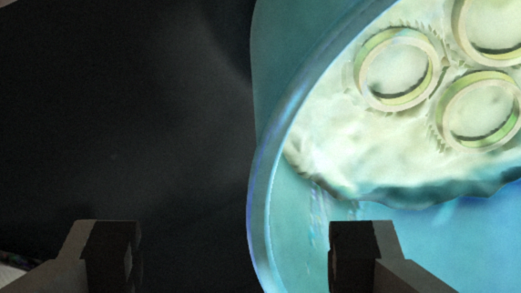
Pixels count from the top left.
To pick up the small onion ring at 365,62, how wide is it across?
0.031 meters.
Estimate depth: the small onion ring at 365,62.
0.232 meters.
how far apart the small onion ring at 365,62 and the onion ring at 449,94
0.039 meters.
